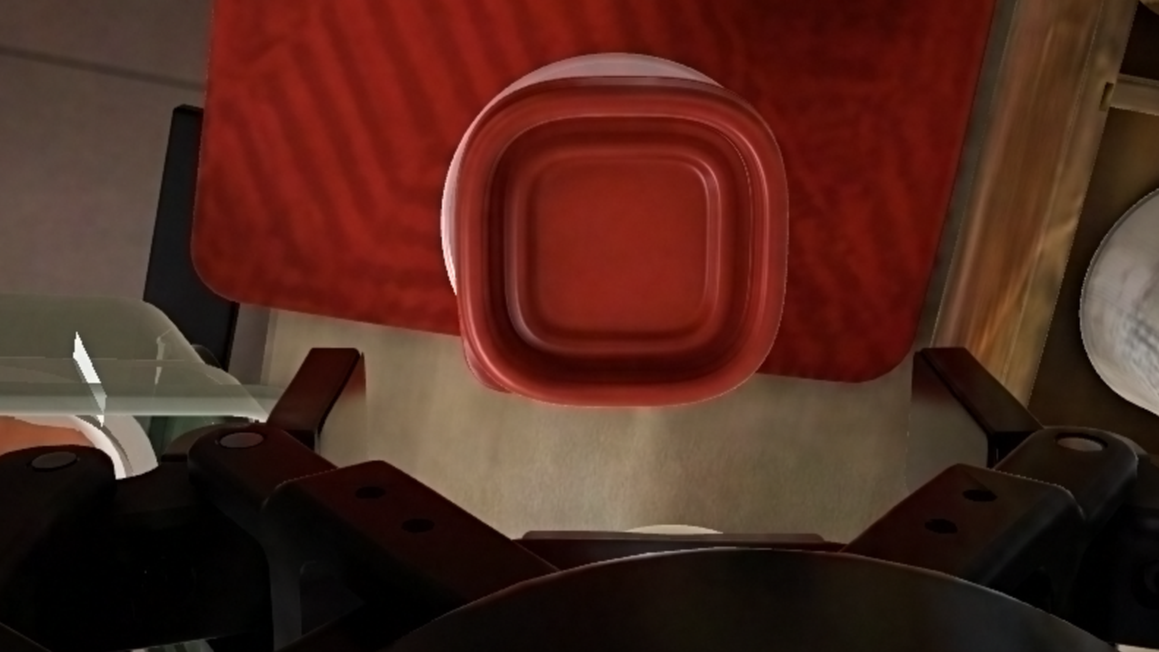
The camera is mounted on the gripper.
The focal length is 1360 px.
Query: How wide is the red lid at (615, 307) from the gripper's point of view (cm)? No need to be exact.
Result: Maybe 7 centimetres.
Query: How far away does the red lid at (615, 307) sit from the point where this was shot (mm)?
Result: 281 millimetres.
